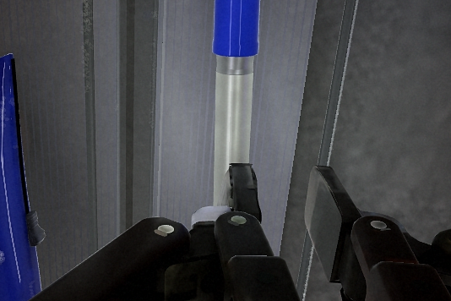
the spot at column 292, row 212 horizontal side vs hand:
Right.
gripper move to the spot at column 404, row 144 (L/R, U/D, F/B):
0.057 m to the right / 0.004 m up / 0.037 m forward.
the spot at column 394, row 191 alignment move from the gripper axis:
0.057 m to the right / 0.017 m down.
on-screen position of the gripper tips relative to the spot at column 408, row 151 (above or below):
Below.
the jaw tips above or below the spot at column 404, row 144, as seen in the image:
Below.
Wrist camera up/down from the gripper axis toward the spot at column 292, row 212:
Down.
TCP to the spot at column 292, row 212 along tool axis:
0.047 m.
